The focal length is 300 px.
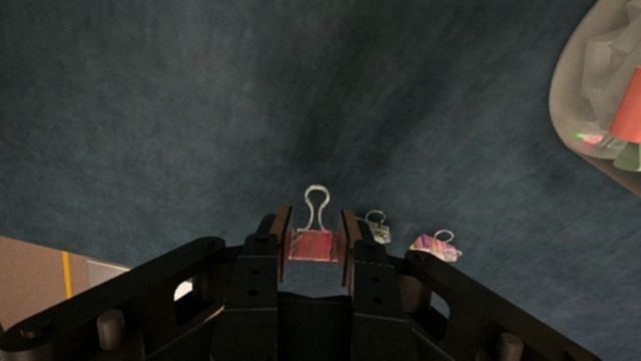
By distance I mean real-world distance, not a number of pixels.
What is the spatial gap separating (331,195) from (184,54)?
4.06 inches

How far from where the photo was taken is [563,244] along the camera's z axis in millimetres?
198

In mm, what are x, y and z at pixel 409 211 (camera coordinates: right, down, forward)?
(54, 19, 184)

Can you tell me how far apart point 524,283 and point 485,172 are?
111 mm

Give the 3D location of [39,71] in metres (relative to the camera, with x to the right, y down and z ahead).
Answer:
(-0.131, -0.051, 0.141)

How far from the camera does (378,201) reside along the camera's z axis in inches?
7.10

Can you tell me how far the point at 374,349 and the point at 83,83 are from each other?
0.557ft

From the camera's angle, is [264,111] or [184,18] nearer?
[184,18]

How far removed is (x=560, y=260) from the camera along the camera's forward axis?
20.7 centimetres

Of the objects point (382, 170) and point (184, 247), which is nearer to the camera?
point (184, 247)

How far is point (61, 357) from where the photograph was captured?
0.064 metres

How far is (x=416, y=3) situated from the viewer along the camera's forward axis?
0.124m

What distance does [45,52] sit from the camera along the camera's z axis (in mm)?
136

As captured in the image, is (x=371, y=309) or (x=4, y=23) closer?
(x=371, y=309)

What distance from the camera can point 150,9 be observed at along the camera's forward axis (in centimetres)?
12.6

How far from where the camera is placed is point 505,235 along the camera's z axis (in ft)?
0.638

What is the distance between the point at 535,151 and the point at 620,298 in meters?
0.168
